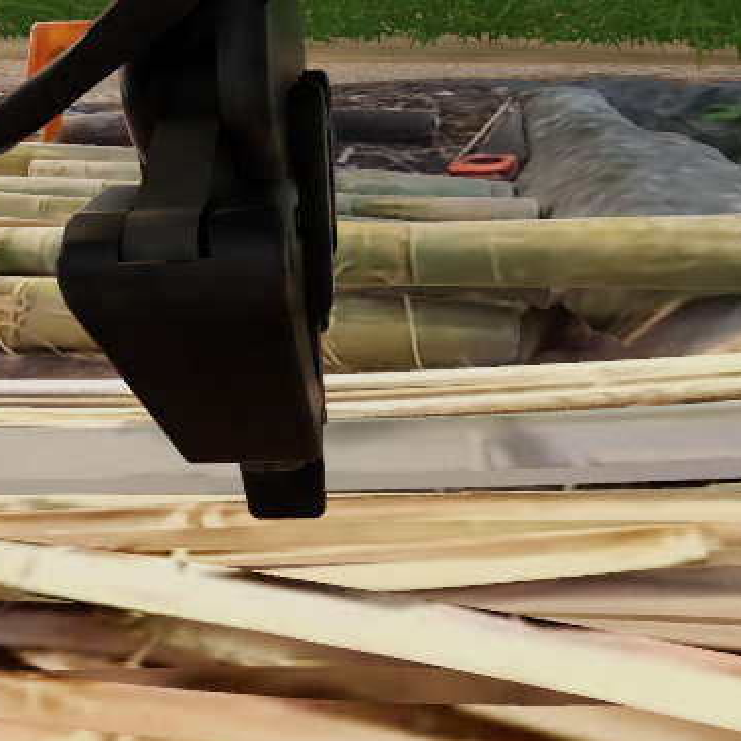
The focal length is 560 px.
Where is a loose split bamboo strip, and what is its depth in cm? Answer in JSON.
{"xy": [285, 715], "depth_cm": 21.2}
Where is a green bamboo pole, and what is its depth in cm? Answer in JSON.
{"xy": [421, 246], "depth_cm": 52.8}
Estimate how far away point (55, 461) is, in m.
0.162
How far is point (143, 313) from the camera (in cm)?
6.7
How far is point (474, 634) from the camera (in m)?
0.221
